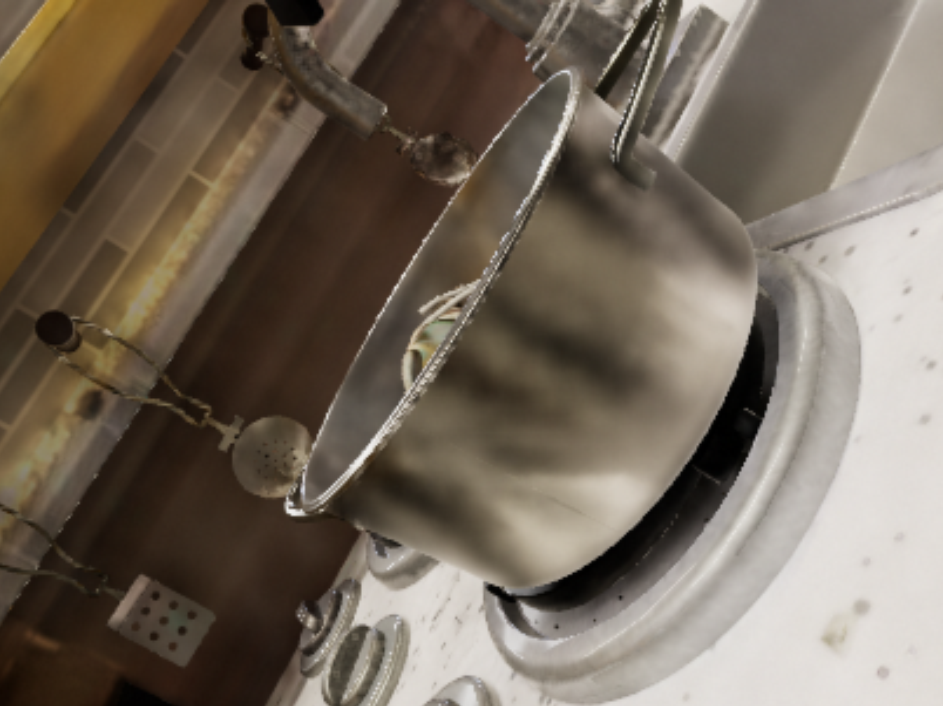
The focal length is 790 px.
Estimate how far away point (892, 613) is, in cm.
13.0
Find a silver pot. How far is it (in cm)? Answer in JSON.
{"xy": [599, 223], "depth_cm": 15.3}
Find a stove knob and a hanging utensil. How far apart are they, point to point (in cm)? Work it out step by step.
Stove knob: at (327, 613), depth ≈ 39.5 cm
Hanging utensil: at (263, 428), depth ≈ 41.1 cm
Offset across the image ≈ 9.8 cm
Depth offset = 41.1 − 39.5 = 1.6 cm
Total distance = √(offset across the image² + depth offset²) = √(9.8² + 1.6²) = 9.9 cm
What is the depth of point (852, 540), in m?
0.14
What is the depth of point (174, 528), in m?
0.44
